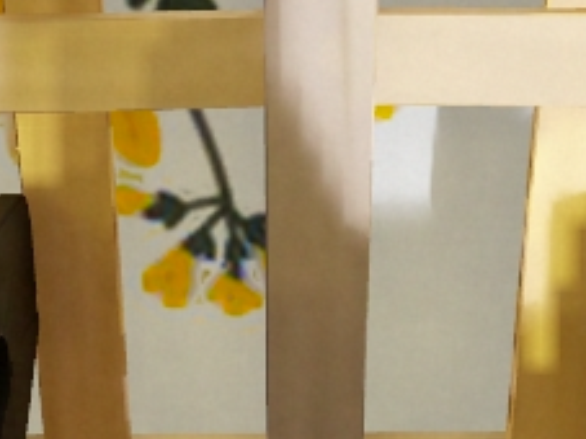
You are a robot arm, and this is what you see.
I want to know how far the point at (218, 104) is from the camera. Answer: ~115 millimeters
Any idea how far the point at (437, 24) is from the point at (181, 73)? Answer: ~24 millimeters
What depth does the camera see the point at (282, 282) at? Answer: ~121 millimeters
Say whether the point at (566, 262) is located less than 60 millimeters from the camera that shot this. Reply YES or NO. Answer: NO
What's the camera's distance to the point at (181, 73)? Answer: ~113 millimeters
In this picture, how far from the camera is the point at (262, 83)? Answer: ~114 millimeters
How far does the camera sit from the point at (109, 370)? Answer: ~127 millimeters
